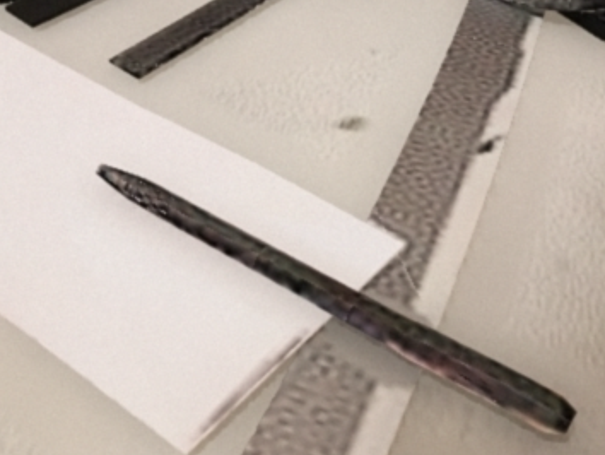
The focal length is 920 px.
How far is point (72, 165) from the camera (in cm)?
25.2
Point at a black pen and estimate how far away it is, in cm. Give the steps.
Position in the image: (364, 317)
Edge pixels: (99, 177), (572, 423)
Apparent size = √((572 - 99)² + (423 - 177)²) = 533 px
Actual size ≈ 12.8 cm
Depth = focal length · actual size / apparent size = 920 · 12.8 / 533 = 22.1 cm
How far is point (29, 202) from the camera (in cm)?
24.0
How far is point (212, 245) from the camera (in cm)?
22.4
